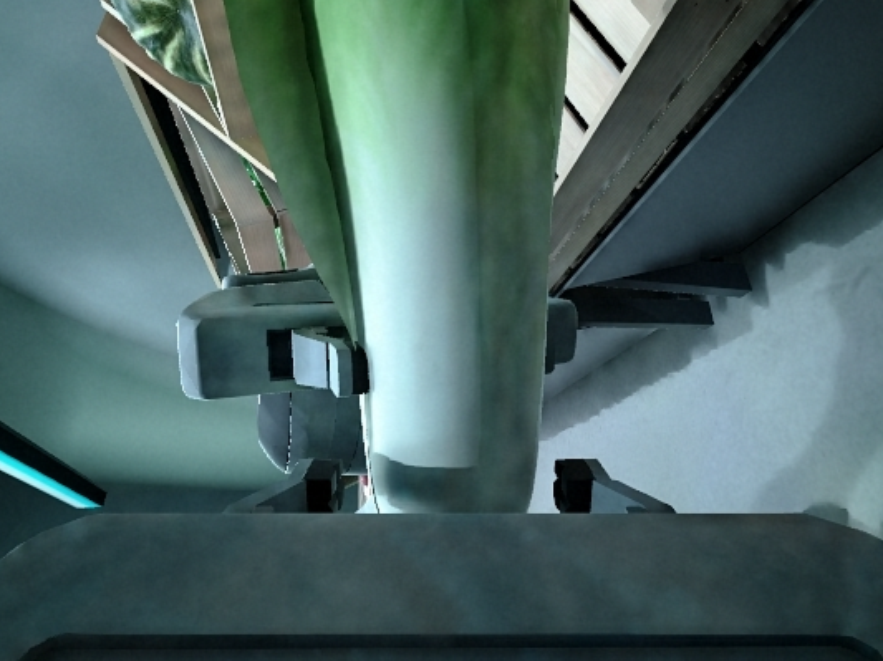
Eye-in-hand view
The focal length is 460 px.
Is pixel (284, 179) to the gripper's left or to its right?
Left
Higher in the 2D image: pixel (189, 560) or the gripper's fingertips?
The gripper's fingertips
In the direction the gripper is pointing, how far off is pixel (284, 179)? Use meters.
0.007 m
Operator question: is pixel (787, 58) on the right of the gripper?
Yep
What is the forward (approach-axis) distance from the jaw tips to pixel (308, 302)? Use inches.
3.7 in
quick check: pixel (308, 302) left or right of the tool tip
Left
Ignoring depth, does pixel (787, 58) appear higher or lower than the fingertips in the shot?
Higher
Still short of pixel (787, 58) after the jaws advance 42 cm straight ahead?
Nope
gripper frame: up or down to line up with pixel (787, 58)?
Up
